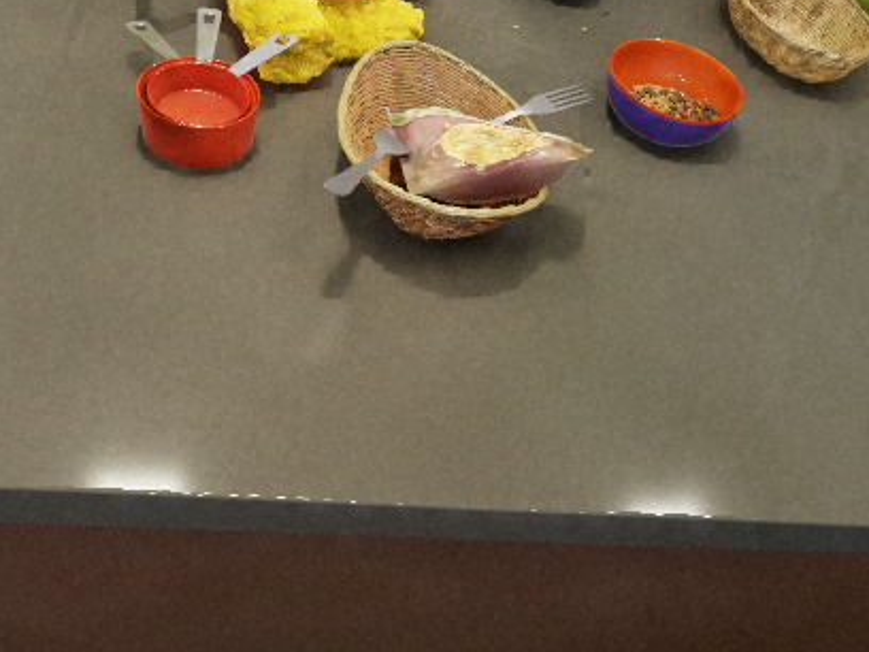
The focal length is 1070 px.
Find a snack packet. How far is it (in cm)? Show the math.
Position in the image: (520, 158)
Opposite edges: (474, 204), (491, 121)
Span in the image = √((491 - 474)² + (204 - 121)²) = 85 px
Physical span ≈ 7.1 cm
Distance = focal length · physical span / span in the image = 1070 · 7.1 / 85 = 89.4 cm
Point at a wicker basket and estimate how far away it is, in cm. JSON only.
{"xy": [354, 79], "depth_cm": 88.9}
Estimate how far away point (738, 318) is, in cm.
89.8
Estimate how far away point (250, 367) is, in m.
0.739
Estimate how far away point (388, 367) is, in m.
0.770
